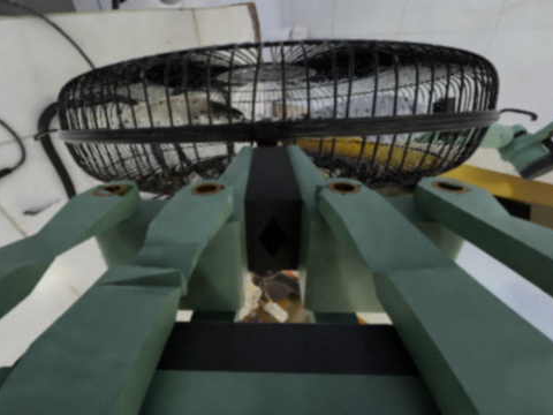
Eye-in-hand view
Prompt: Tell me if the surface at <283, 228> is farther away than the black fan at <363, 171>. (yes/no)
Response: no

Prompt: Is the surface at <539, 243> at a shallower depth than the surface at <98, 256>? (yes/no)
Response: yes

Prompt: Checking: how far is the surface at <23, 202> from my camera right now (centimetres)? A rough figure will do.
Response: 34 cm

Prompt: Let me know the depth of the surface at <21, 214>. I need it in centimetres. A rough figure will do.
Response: 35 cm

